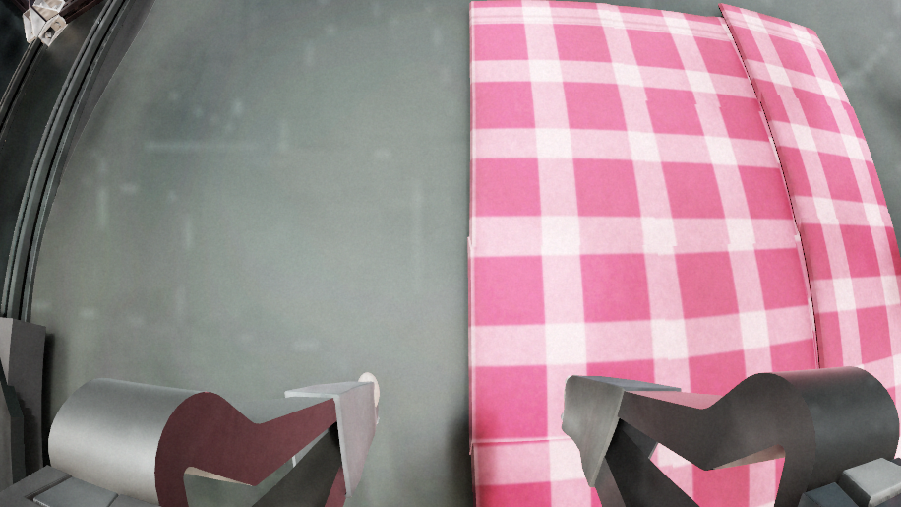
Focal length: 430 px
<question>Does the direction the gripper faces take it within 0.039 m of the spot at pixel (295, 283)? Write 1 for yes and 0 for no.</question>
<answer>0</answer>
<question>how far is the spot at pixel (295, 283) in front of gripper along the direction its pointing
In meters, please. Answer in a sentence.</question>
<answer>Measured along the approach axis, the fingertips are short of the spot at pixel (295, 283) by 0.061 m.</answer>
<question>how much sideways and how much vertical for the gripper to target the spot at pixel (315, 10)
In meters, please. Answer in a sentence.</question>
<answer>For a straight-on approach to the spot at pixel (315, 10), shift the end effector 0.088 m left and 0.190 m up.</answer>
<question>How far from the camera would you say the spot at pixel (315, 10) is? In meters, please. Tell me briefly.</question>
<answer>The spot at pixel (315, 10) sits 0.213 m from the camera.</answer>
